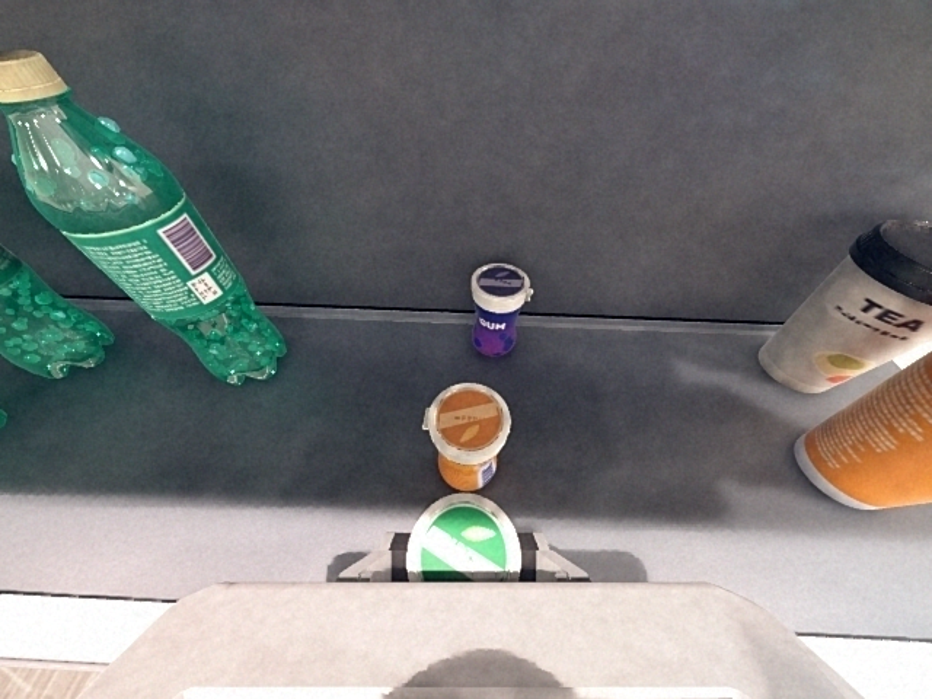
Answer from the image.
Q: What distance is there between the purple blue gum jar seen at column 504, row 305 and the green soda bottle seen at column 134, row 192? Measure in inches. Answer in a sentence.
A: Going straight from the purple blue gum jar seen at column 504, row 305 to the green soda bottle seen at column 134, row 192 covers 9.4 in.
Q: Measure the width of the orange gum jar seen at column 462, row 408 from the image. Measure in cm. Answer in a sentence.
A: The width of the orange gum jar seen at column 462, row 408 is 4.8 cm.
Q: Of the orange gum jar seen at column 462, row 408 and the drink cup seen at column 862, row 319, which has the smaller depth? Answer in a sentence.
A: Of the orange gum jar seen at column 462, row 408 and the drink cup seen at column 862, row 319, the camera is closer to the orange gum jar.
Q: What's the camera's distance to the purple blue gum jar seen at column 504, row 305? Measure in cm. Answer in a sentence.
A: The camera is separated from the purple blue gum jar seen at column 504, row 305 by 26.7 cm.
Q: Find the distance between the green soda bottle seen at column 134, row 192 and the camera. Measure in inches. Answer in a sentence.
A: The z-distance from the camera to the green soda bottle seen at column 134, row 192 is 6.9 in.
